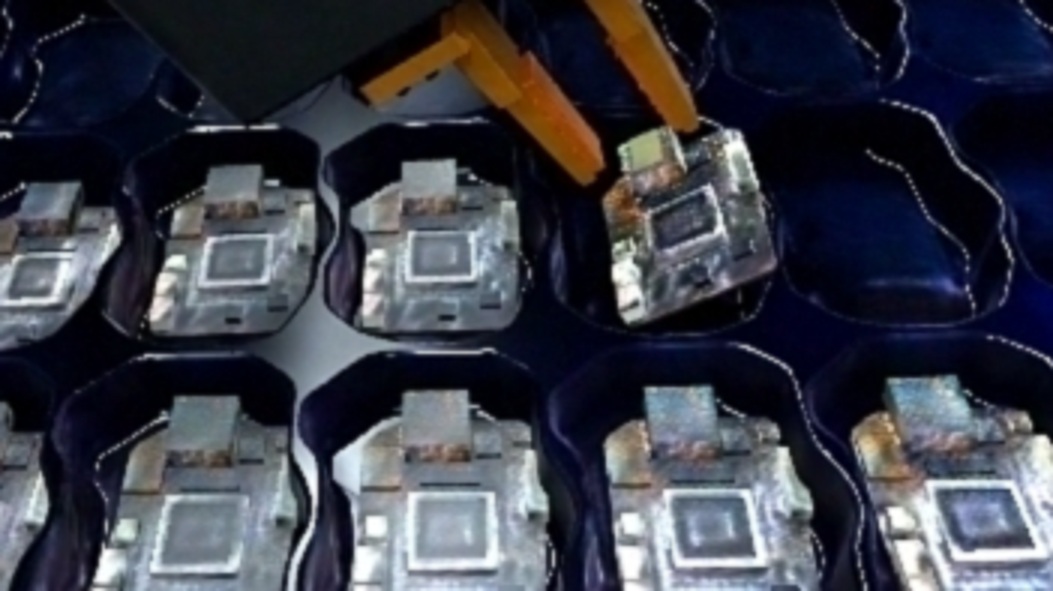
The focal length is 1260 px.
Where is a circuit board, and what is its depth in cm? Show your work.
Pixel: (667, 247)
Edges: (609, 238), (761, 200)
Span in pixels = √((761 − 609)² + (238 − 200)²) = 157 px
Physical span ≈ 4.0 cm
Depth = focal length × physical span ÷ span in pixels = 1260 × 4.0 ÷ 157 = 32.1 cm
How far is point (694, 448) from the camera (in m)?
0.265
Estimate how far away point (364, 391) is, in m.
0.280
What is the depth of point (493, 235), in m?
0.324
